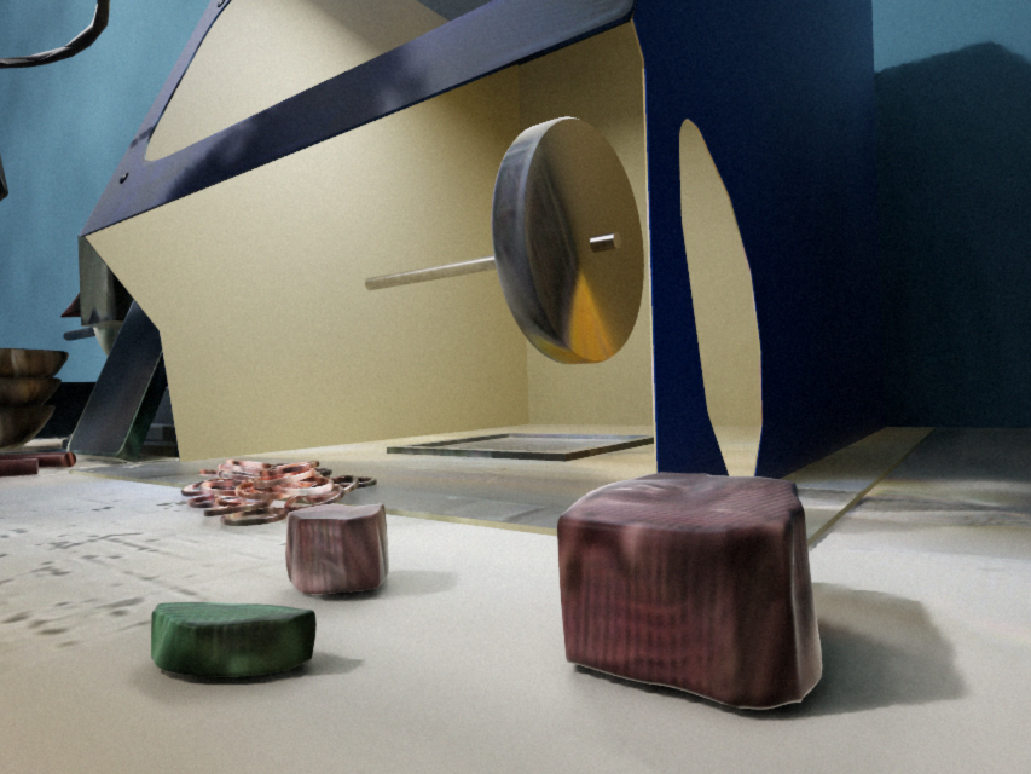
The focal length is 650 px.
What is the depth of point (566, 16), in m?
0.173
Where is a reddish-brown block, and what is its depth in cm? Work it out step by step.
Pixel: (707, 610)
Opposite edges: (559, 591), (813, 591)
Size in pixels = 813 − 559 = 254 px
Actual size ≈ 3.4 cm
Distance = focal length × actual size / size in pixels = 650 × 3.4 / 254 = 8.7 cm
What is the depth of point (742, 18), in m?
0.229
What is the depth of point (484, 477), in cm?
28.3
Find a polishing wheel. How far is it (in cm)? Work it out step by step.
Pixel: (550, 273)
Opposite edges: (550, 121), (584, 363)
Size in pixels = √((584 − 550)² + (363 − 121)²) = 244 px
Actual size ≈ 13.6 cm
Distance = focal length × actual size / size in pixels = 650 × 13.6 / 244 = 36.2 cm
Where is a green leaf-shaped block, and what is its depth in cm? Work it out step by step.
Pixel: (204, 631)
Opposite edges: (151, 639), (315, 639)
Size in pixels = 315 − 151 = 164 px
Actual size ≈ 2.5 cm
Distance = focal length × actual size / size in pixels = 650 × 2.5 / 164 = 9.9 cm
